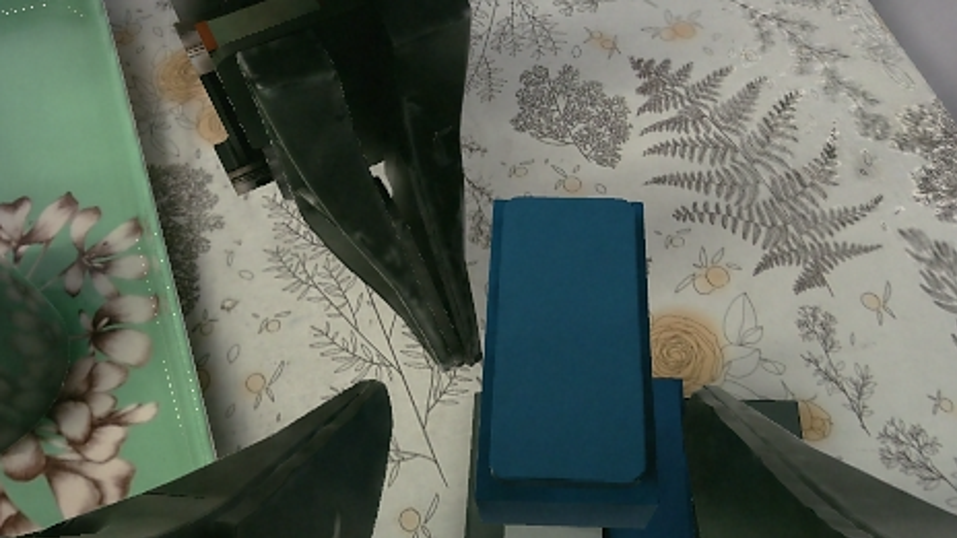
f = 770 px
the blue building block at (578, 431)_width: 32 mm.
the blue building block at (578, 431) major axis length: 64 mm.
